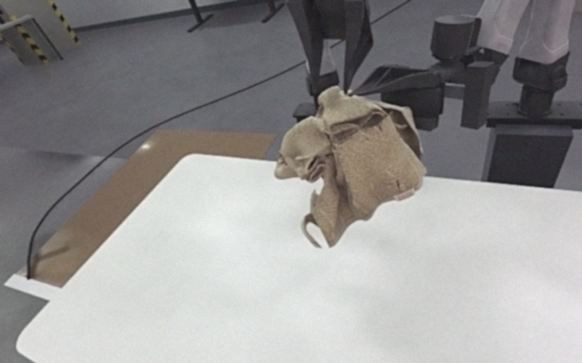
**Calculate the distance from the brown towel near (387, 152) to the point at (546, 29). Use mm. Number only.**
454

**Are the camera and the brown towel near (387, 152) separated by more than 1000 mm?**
No.

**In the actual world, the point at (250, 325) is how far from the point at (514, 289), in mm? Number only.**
419

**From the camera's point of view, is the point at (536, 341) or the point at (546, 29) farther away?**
point at (546, 29)

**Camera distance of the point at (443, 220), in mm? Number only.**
625

